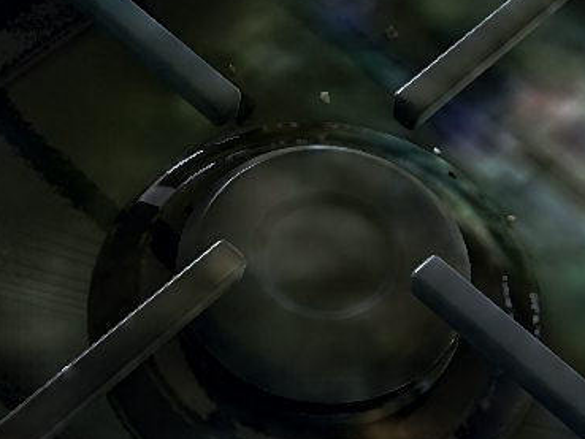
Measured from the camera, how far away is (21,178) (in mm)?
351

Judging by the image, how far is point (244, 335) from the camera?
0.302 m

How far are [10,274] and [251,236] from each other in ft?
0.215

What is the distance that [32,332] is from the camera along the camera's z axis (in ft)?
1.075

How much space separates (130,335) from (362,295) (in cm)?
6.4

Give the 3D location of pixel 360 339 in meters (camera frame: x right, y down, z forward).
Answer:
(0.015, 0.027, 0.303)

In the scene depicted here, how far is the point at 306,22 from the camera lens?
38.5cm

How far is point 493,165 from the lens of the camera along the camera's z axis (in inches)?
14.27

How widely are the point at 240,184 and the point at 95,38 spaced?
80 millimetres

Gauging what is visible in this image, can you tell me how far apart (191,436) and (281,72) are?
0.114 meters

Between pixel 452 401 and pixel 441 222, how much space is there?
0.043 metres

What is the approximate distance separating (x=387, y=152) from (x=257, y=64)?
48 mm

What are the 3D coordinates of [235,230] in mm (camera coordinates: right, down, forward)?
(-13, 3, 316)

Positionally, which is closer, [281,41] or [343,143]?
[343,143]

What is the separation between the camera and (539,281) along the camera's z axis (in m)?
0.344

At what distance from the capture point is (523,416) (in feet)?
1.063

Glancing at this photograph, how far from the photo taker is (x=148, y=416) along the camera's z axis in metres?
0.315

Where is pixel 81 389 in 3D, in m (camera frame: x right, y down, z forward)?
(-0.041, 0.033, 0.261)

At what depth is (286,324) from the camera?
0.996ft
